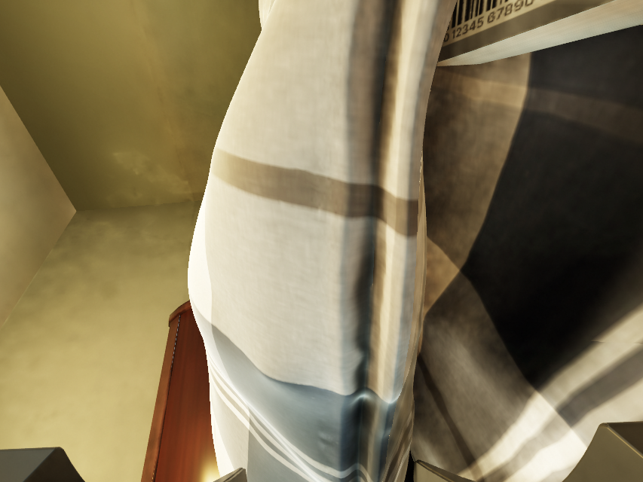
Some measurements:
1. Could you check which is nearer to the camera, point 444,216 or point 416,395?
Point 444,216
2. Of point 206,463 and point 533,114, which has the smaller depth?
Point 533,114
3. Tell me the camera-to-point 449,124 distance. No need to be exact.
~13cm
